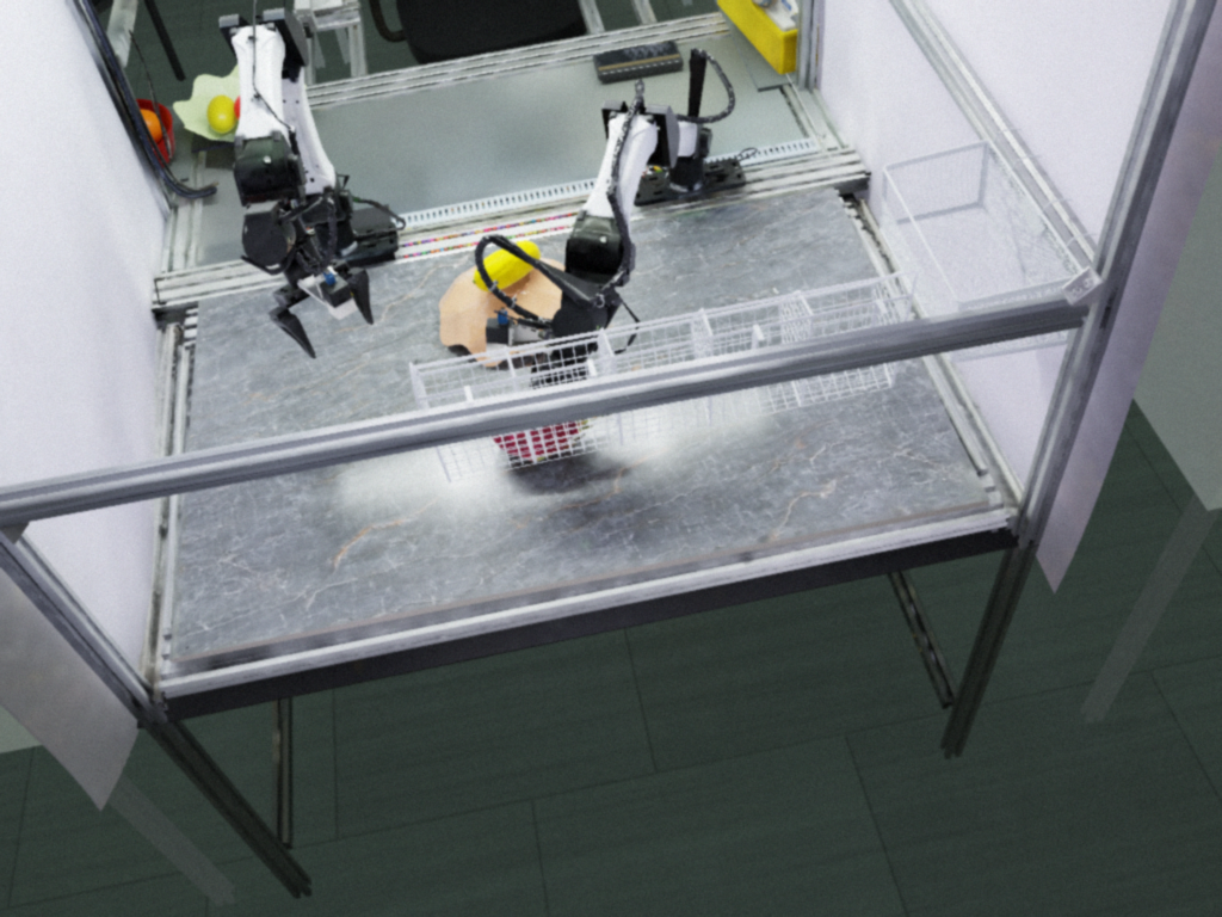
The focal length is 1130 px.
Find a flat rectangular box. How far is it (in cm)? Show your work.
Position in the image: (648, 61)
Opposite edges: (595, 67), (679, 53)
Size in the image = sqrt((679 - 595)^2 + (67 - 53)^2) = 85 px
Actual size ≈ 16.9 cm
Distance = focal length * actual size / size in the image = 1130 * 16.9 / 85 = 224.7 cm
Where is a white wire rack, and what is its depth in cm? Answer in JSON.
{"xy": [418, 381], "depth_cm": 127.8}
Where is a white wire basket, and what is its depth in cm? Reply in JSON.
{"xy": [1029, 205], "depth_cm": 132.3}
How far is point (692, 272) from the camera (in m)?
1.85
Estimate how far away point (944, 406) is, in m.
1.65
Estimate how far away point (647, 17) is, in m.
2.38
